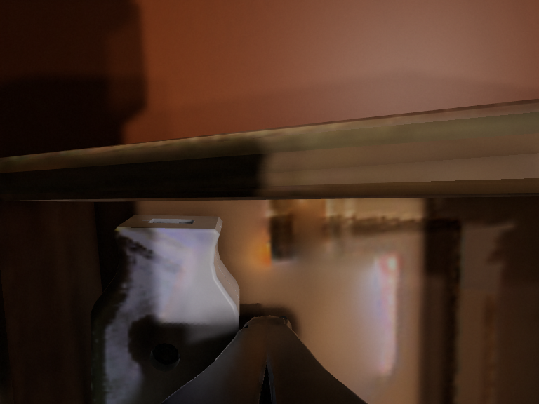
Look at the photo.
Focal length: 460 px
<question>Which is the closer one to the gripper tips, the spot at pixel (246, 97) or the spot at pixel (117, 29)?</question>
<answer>The spot at pixel (246, 97)</answer>
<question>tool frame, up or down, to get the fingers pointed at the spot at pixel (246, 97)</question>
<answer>Up</answer>
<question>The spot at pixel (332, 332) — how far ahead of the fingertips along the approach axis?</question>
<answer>Approximately 9 mm</answer>
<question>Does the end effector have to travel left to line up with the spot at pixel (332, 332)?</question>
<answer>No</answer>
